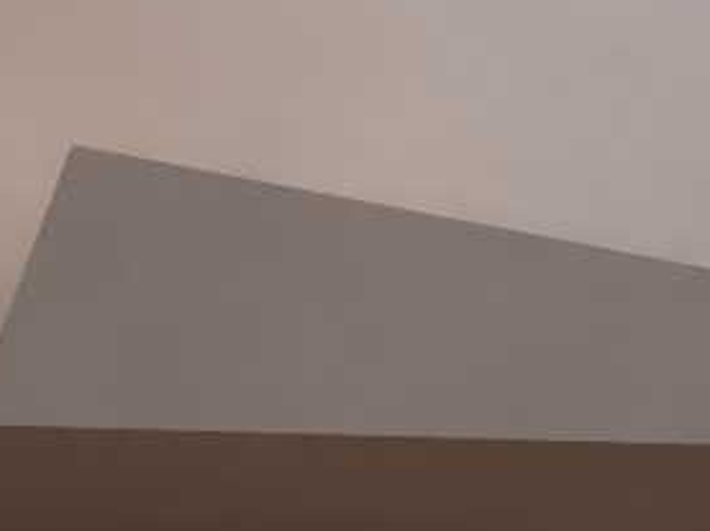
Where along the depth axis is the spot at column 613, row 14, counting from the camera? -> roughly 751 millimetres
Find how much deeper the spot at column 344, row 155 is than the gray tapered block at column 529, row 434 in this image. -> roughly 123 millimetres
How much deeper does the spot at column 339, row 129 sit in the image than the spot at column 488, row 504? -> roughly 121 millimetres
Is it the spot at column 93, row 37 or the spot at column 680, row 527 that's closer to the camera? -> the spot at column 680, row 527
What depth does the camera see the spot at column 319, row 311 at? -> roughly 607 millimetres
Quick check: how far is the spot at column 93, row 37 from the gray tapered block at column 529, row 434? -> roughly 201 millimetres
